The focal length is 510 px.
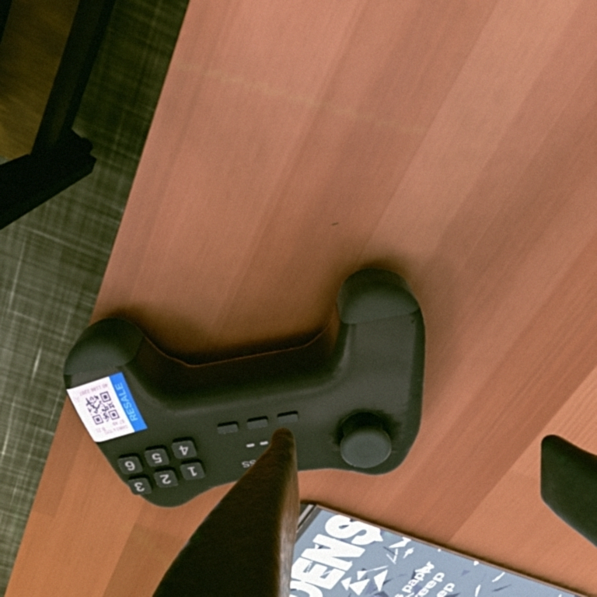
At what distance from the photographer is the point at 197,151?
0.207 metres

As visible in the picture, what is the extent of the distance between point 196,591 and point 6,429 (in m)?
0.964

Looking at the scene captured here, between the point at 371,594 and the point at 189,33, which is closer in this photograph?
the point at 189,33

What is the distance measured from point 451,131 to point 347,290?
0.248 feet

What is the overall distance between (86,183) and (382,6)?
1.978 ft

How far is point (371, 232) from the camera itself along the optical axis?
222 millimetres

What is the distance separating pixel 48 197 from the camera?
0.514m

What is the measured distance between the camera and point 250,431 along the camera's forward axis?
0.218 metres

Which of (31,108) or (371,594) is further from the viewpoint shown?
(31,108)

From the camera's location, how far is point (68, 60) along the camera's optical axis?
0.510m

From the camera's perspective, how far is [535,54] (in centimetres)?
19.1

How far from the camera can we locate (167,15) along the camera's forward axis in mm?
606

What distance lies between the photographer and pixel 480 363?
0.821ft

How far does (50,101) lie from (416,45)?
1.495 feet

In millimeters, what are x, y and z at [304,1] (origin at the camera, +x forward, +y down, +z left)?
(184, -108, -2)

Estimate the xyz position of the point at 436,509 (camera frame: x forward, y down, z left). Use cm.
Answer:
(29.4, 12.2, -8.0)

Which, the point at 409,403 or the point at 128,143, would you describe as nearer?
the point at 409,403
